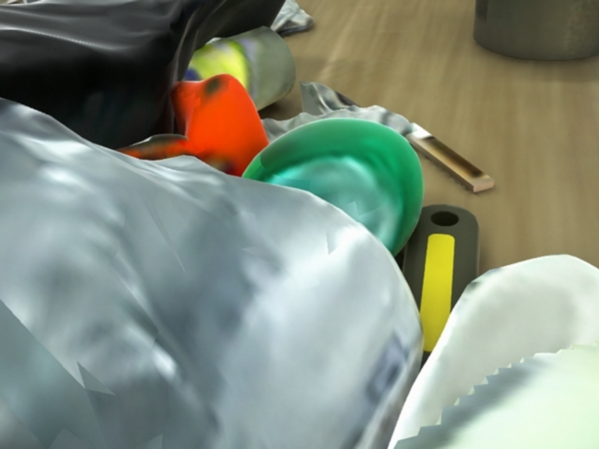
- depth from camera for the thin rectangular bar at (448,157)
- From the look of it, the thin rectangular bar at (448,157) is 321 mm from the camera.
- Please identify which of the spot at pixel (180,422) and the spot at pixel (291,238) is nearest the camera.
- Of the spot at pixel (180,422) and the spot at pixel (291,238), the one in front from the camera's view is the spot at pixel (180,422).
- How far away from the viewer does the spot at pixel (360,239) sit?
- In camera coordinates, the spot at pixel (360,239) has a depth of 184 mm.
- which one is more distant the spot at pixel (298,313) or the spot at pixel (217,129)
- Of the spot at pixel (298,313) and the spot at pixel (217,129), the camera is farther from the spot at pixel (217,129).
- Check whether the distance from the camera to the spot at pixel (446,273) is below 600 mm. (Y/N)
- Y.
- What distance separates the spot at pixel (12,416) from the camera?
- In this image, the depth of the spot at pixel (12,416) is roughly 123 mm.
